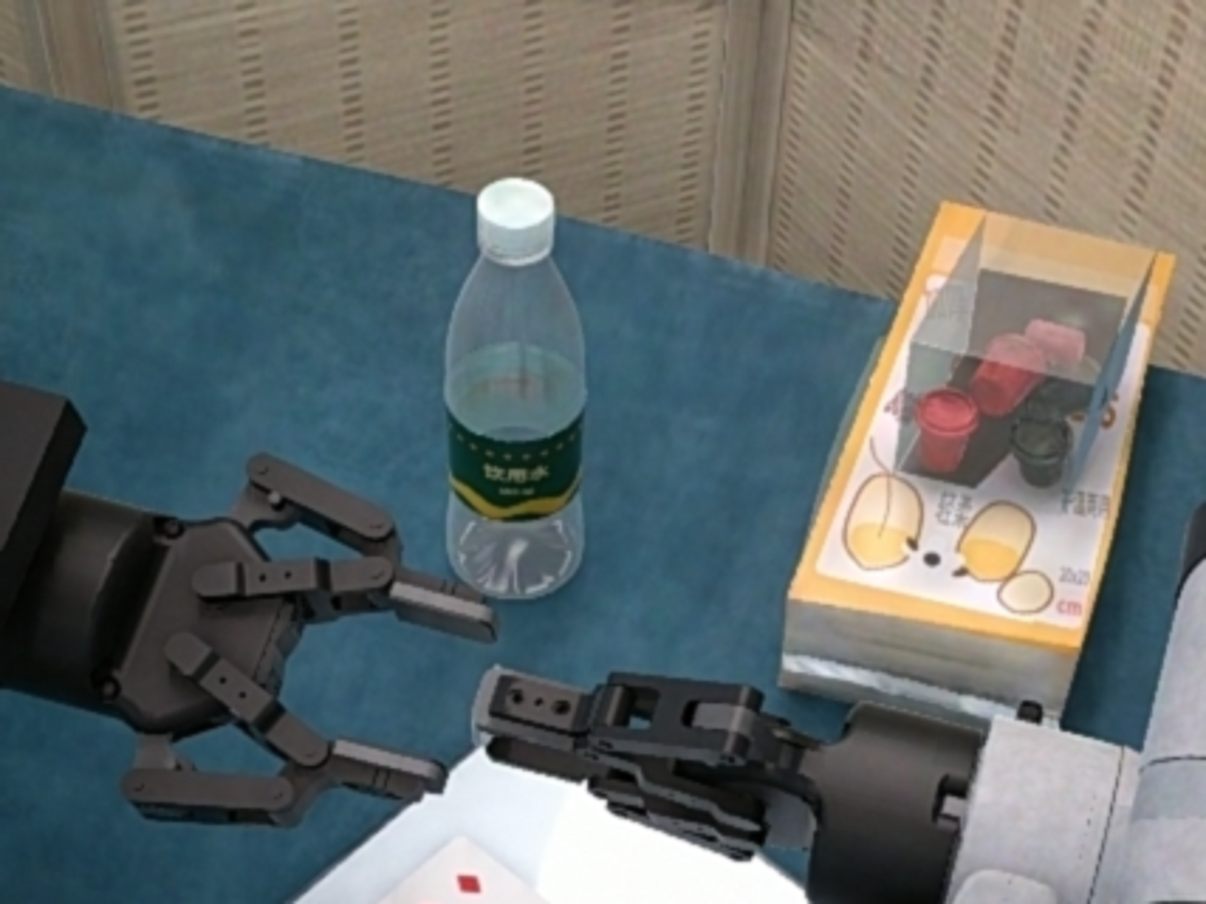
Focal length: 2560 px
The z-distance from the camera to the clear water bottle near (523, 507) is 114.1 centimetres.
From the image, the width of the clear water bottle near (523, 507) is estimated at 6.0 centimetres.
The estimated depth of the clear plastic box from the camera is 111.0 centimetres.
